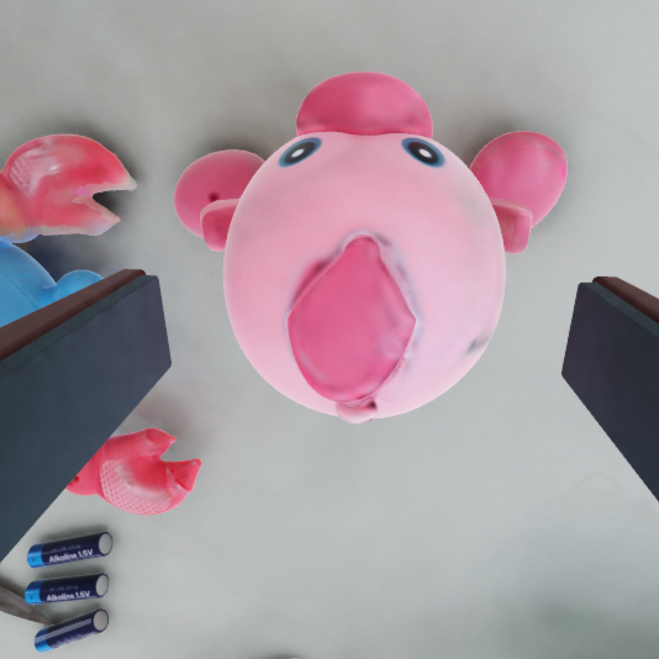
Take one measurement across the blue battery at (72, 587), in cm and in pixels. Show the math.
True size ≈ 5.1 cm
Opposite edges: (24, 593), (108, 584)
Size in pixels = √((108 − 24)² + (593 − 584)²) = 84 px
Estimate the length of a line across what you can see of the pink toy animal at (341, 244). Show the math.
True size ≈ 6.7 cm
Opposite edges: (272, 387), (415, 91)
Size in pixels = √((415 − 272)² + (387 − 91)²) = 329 px
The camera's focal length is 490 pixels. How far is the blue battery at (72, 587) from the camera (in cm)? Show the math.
Distance = focal length × true size / size in pixels = 490 × 5.1 / 84 = 29.8 cm
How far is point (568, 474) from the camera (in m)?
0.263
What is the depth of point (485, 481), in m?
0.268
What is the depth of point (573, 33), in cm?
19.8
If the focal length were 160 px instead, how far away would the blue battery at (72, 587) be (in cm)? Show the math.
Distance = focal length × true size / size in pixels = 160 × 5.1 / 84 = 9.7 cm
